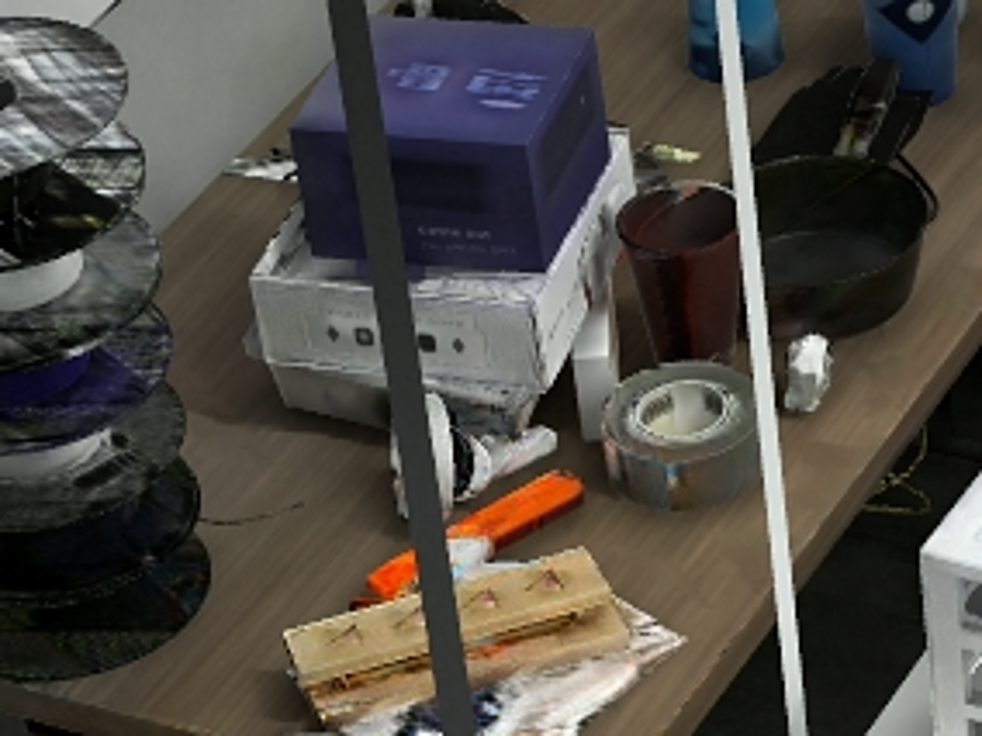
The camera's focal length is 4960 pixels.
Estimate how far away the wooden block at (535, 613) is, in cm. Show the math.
Actual size: about 7.7 cm
Edges: (521, 563), (552, 669)
Apparent size = sqrt((552 - 521)^2 + (669 - 563)^2) = 110 px
Distance from the camera = focal length * actual size / apparent size = 4960 * 7.7 / 110 = 347.2 cm
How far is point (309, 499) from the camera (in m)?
3.489
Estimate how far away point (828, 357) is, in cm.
349.5
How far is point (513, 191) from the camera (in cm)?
337.3
